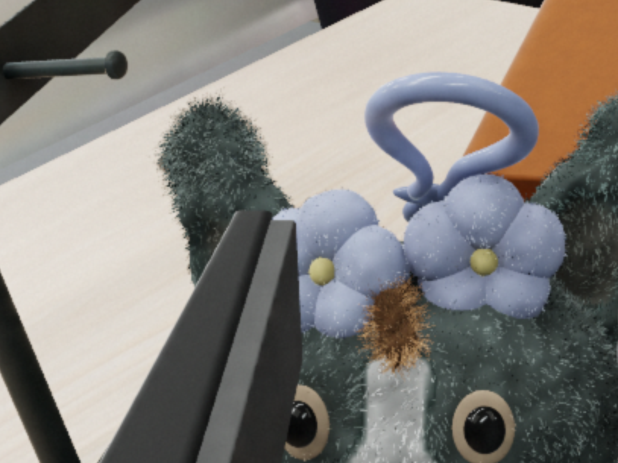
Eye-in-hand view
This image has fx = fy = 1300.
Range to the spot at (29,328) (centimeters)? 64.7cm.
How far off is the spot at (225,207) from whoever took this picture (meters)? 0.239m.
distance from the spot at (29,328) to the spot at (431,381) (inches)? 18.1in.
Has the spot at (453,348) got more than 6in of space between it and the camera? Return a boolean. True
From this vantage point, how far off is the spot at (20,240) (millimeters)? 733mm.
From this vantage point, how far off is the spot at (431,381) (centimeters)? 21.3cm.
